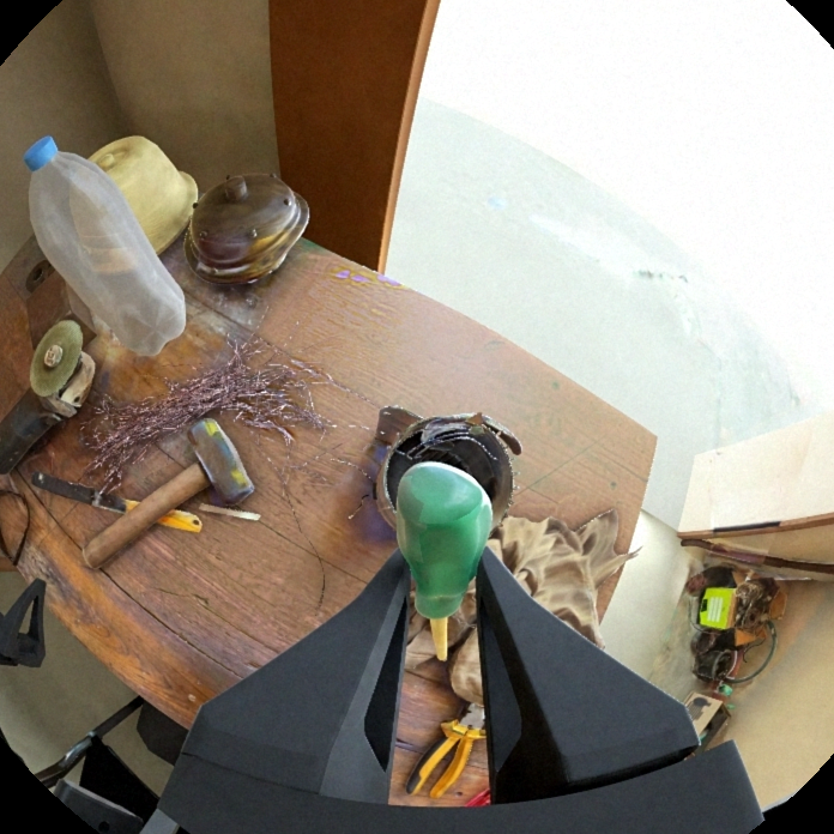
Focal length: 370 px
depth of the hammer at 218,454: 367 mm
forward reach from the jaw tips to the clear water bottle at 96,212: 161 mm
the clear water bottle at 96,212 lateral side relative to the gripper: Left
fingertip-to-hammer at 218,454 lateral offset: Left 243 mm
TCP vertical move in camera frame for the clear water bottle at 96,212: Up
